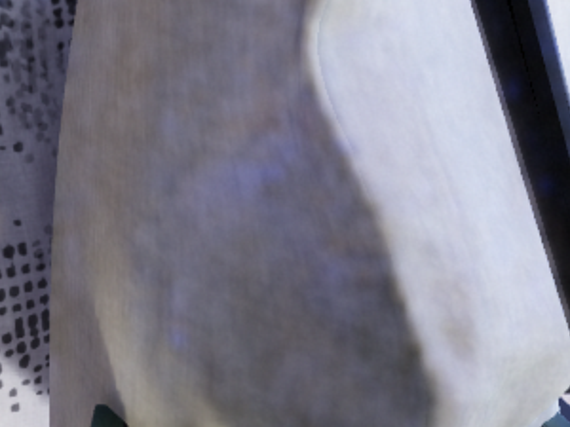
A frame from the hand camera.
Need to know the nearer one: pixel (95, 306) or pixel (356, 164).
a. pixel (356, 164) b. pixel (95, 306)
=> a
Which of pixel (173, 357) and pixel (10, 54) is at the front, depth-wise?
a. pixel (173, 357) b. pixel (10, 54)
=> a
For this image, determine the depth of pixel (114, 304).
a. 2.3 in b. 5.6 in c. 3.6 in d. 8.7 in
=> b
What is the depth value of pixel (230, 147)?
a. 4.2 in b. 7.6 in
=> a
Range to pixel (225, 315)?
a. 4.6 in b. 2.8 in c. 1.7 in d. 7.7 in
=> a
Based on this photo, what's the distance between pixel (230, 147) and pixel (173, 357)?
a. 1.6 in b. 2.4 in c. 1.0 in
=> a
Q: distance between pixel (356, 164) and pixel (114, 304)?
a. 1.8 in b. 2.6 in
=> b
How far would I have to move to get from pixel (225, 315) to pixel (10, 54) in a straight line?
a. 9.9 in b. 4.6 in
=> a
